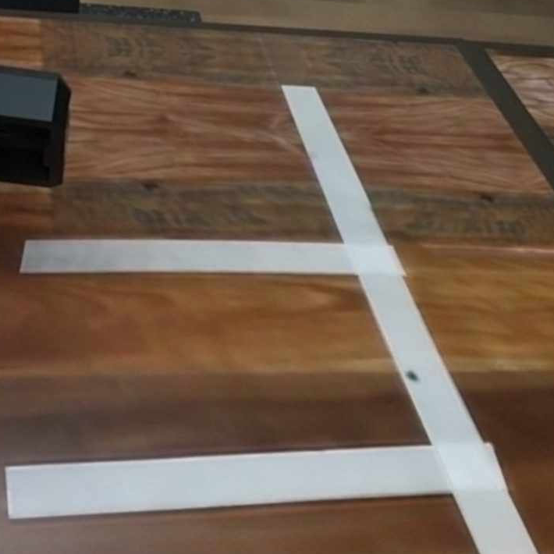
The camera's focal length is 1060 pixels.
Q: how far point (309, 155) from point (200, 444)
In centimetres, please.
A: About 24.3 cm
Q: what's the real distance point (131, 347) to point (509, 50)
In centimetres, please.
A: About 45.1 cm
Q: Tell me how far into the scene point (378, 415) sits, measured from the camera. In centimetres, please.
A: About 48.9 cm
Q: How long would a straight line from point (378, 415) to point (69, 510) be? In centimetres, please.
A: About 15.0 cm
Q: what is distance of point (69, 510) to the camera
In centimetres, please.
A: About 41.5 cm
